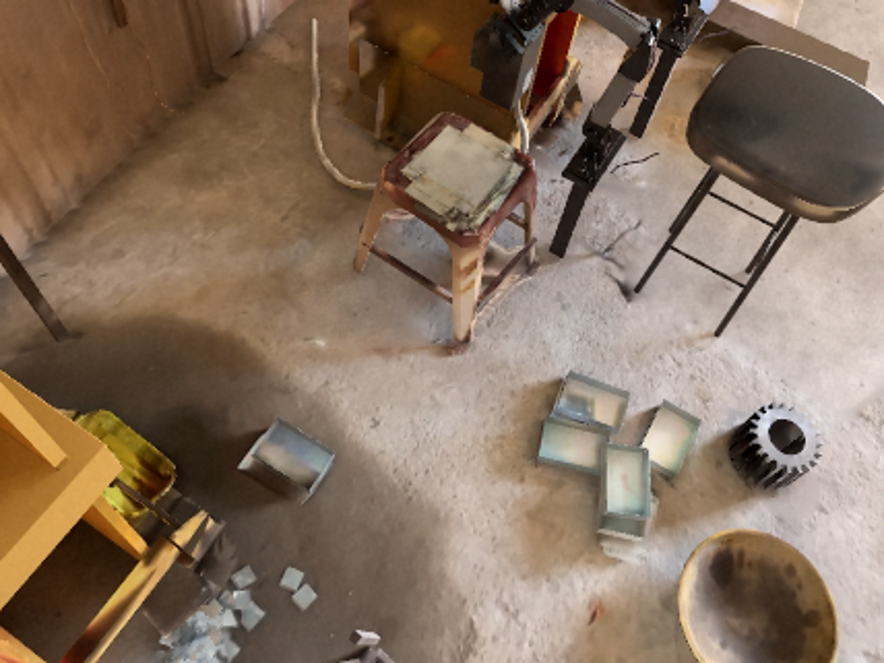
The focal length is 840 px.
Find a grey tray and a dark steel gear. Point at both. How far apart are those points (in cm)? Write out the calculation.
Grey tray: at (618, 500), depth ≈ 229.0 cm
Dark steel gear: at (748, 440), depth ≈ 235.8 cm
Offset in the image plane ≈ 40.5 cm
Depth offset = 235.8 - 229.0 = 6.8 cm
Straight-line distance = √(offset in the image plane² + depth offset²) = √(40.5² + 6.8²) = 41.1 cm
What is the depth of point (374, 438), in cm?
236.9
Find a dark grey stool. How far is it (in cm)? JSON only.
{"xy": [767, 137], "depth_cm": 210.7}
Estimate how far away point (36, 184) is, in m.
2.474
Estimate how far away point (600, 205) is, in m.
2.875
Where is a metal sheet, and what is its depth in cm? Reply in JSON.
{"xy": [457, 178], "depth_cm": 219.4}
